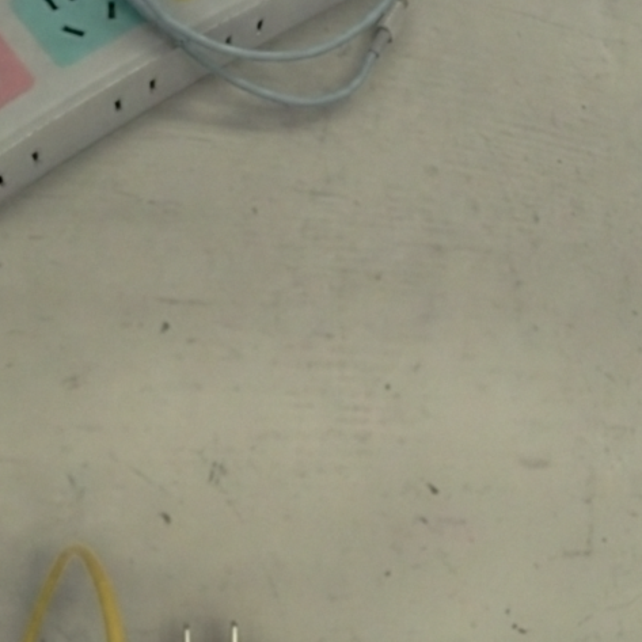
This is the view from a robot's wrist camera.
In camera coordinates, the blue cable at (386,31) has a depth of 22.8 centimeters.
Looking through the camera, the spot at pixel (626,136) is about 25.2 centimeters away.
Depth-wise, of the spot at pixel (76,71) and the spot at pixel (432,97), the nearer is the spot at pixel (76,71).
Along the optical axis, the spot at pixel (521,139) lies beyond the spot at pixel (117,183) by 3.7 centimeters.
